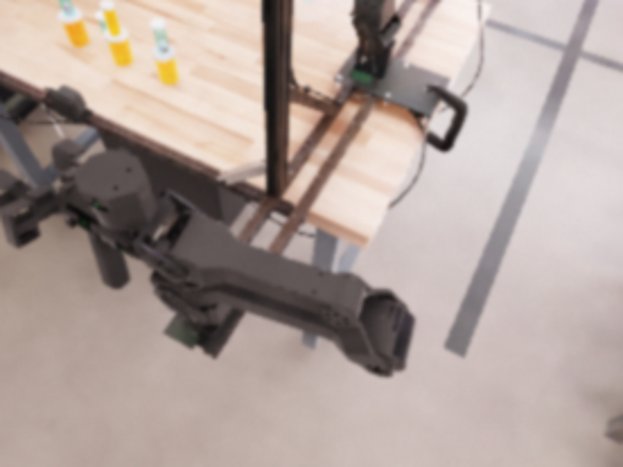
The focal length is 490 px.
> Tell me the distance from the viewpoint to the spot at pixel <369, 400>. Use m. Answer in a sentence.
The camera is separated from the spot at pixel <369, 400> by 1.49 m.
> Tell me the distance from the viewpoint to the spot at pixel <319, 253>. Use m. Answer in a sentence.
The camera is separated from the spot at pixel <319, 253> by 1.05 m.
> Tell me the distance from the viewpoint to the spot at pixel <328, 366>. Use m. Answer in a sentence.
The camera is separated from the spot at pixel <328, 366> by 1.53 m.
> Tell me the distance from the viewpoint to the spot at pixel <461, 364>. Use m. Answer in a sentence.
The camera is separated from the spot at pixel <461, 364> by 1.57 m.
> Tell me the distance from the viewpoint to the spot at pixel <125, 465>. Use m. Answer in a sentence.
The camera is separated from the spot at pixel <125, 465> by 1.35 m.
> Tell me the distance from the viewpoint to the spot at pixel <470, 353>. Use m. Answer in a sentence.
The camera is separated from the spot at pixel <470, 353> by 1.59 m.
